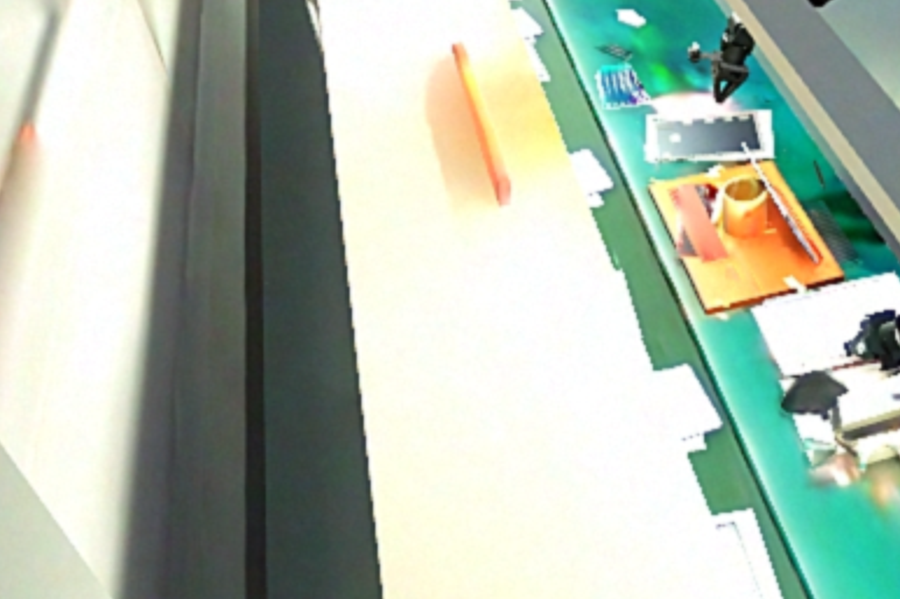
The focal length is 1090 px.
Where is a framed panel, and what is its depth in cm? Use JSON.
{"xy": [714, 134], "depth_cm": 260.1}
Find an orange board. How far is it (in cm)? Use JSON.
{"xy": [768, 257], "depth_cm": 224.0}
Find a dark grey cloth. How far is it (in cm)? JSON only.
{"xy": [819, 397], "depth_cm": 195.3}
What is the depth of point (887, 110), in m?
1.257
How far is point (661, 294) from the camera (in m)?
2.241
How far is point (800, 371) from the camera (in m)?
2.008
